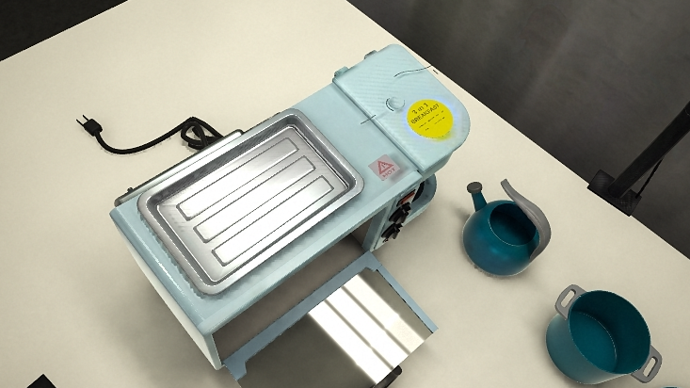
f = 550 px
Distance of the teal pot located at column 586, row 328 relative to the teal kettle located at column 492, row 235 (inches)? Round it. 8
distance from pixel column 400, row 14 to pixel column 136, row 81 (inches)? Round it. 27
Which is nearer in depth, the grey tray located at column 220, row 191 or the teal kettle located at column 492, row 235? grey tray
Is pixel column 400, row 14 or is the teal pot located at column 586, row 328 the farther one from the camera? pixel column 400, row 14
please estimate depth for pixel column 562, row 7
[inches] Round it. 40
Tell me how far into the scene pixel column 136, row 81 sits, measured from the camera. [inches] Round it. 37
